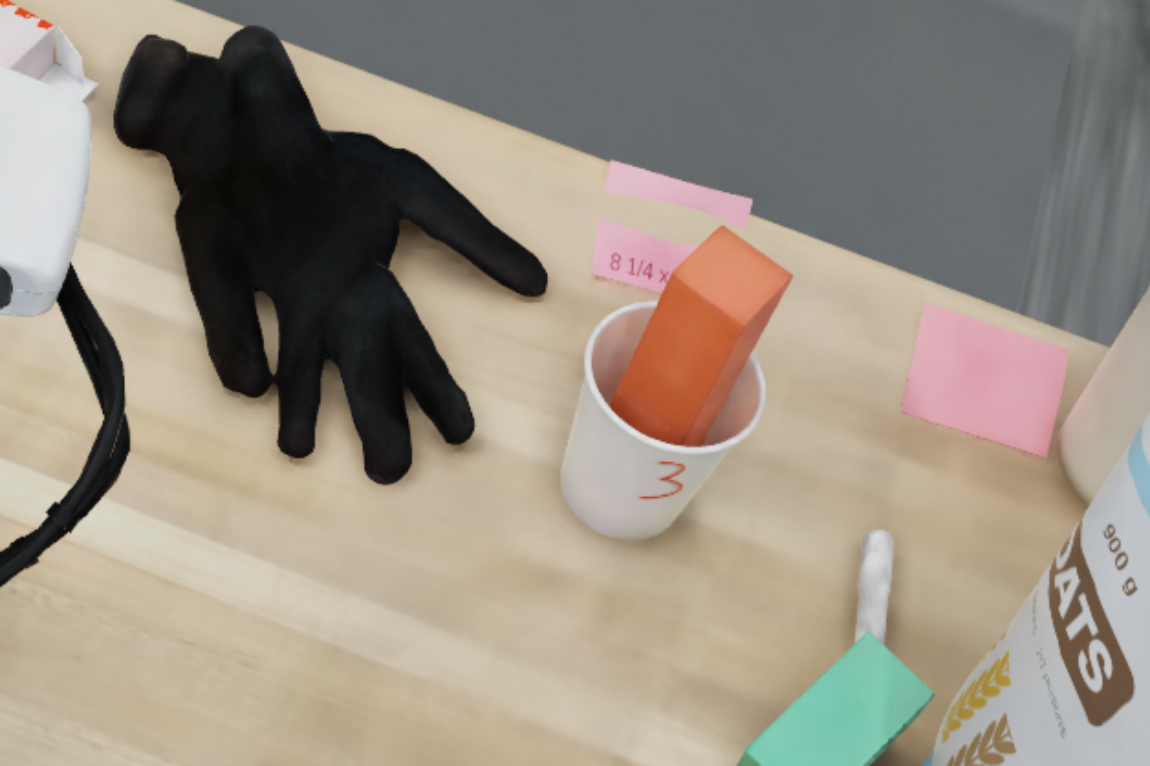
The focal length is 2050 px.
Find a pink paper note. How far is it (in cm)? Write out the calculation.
Pixel: (951, 372)
Edges: (912, 357), (1058, 403)
Size in pixels = √((1058 - 912)² + (403 - 357)²) = 153 px
Actual size ≈ 7.5 cm
Distance from the camera = focal length · actual size / size in pixels = 2050 · 7.5 / 153 = 100.5 cm
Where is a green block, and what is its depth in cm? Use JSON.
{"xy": [826, 721], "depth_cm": 84.2}
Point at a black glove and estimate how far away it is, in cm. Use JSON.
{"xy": [325, 264], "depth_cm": 96.6}
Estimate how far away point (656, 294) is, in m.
1.020
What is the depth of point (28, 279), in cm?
51.6
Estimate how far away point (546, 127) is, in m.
2.514
